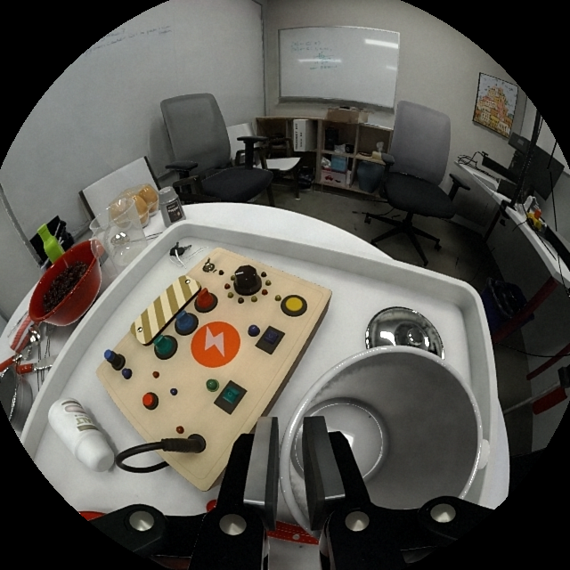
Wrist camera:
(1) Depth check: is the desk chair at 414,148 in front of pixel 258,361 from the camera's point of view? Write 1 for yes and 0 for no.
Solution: 0
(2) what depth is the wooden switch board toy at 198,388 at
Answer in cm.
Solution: 13.1
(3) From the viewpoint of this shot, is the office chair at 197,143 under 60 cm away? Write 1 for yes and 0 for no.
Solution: 0
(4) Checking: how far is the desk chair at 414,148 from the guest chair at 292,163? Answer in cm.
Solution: 102.5
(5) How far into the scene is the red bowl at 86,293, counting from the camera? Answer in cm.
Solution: 19.4
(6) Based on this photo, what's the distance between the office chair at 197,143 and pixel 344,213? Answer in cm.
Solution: 136.9
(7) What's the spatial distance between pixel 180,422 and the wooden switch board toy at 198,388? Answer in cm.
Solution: 2.9
